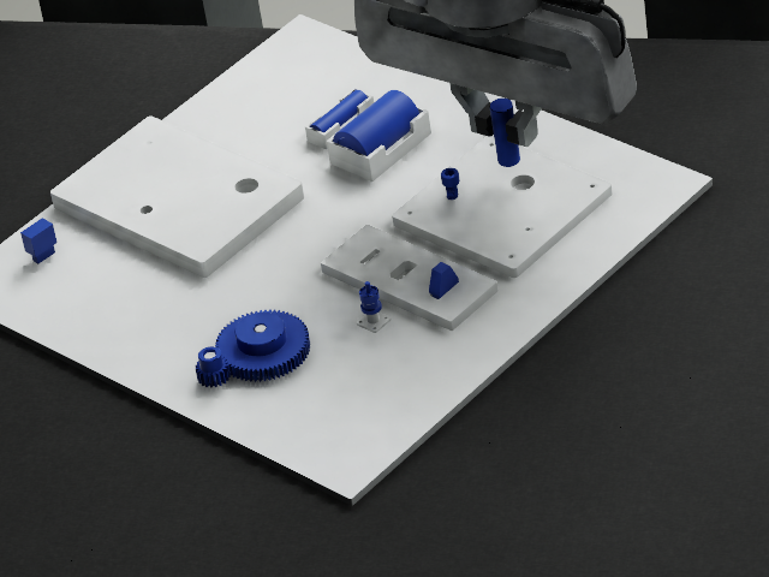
### Tell me if the blue thick cylinder near (388, 126) would slide into a 0.2 ft opening without touching the sides. True or false?
true

